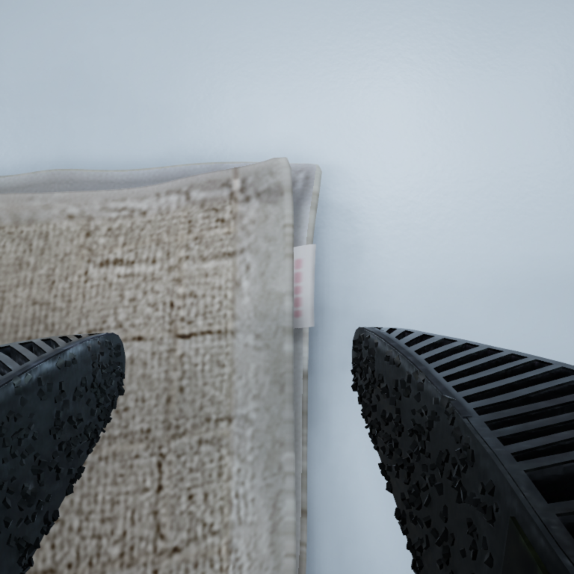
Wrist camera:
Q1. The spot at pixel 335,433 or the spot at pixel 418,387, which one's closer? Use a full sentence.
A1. In this photo, of the spot at pixel 418,387 and the spot at pixel 335,433, the one closer to the camera is the spot at pixel 418,387.

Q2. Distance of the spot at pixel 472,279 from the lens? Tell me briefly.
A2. The depth of the spot at pixel 472,279 is 19.1 centimetres.

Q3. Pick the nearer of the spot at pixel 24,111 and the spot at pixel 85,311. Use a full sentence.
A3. Depth-wise, of the spot at pixel 24,111 and the spot at pixel 85,311, the nearer is the spot at pixel 85,311.

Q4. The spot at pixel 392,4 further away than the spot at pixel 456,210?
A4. Yes

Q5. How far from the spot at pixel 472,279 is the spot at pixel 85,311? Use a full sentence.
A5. Measured point to point, the spot at pixel 85,311 and the spot at pixel 472,279 are 12.0 centimetres apart.

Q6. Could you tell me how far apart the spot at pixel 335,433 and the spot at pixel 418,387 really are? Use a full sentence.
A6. distance from the spot at pixel 335,433 to the spot at pixel 418,387 is roughly 10.2 centimetres

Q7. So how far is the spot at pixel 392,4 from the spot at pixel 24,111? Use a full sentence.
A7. The 3D distance between the spot at pixel 392,4 and the spot at pixel 24,111 comes to 14.8 centimetres.

